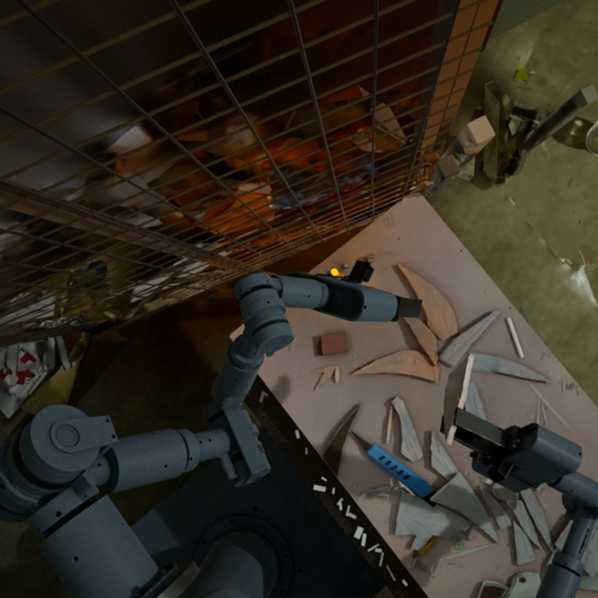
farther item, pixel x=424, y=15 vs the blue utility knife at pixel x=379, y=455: pixel x=424, y=15
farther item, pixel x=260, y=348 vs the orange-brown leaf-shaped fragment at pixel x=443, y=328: the orange-brown leaf-shaped fragment at pixel x=443, y=328
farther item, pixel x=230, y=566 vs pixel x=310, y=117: pixel x=230, y=566
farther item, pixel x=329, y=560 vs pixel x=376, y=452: pixel x=329, y=560
